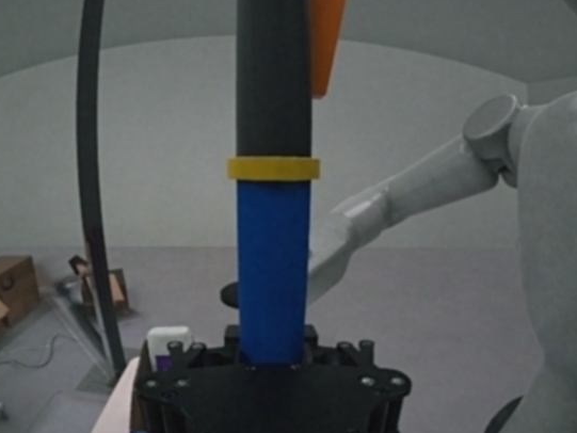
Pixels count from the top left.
<question>what depth is the spot at x=267, y=322 at</question>
<answer>5.0 inches</answer>
<question>what depth is the spot at x=286, y=336 at</question>
<answer>5.0 inches</answer>
<question>what depth is the handle @ x=275, y=240 at</question>
<answer>4.7 inches</answer>
<question>what depth is the spot at x=454, y=147 at</question>
<answer>18.2 inches</answer>
<question>what depth is the spot at x=273, y=187 at</question>
<answer>4.6 inches</answer>
<question>what depth is the spot at x=570, y=426 at</question>
<answer>8.2 inches</answer>
<question>is the spot at x=279, y=291 closer than 9 inches to the camera
Write 1 for yes and 0 for no.</question>
<answer>1</answer>
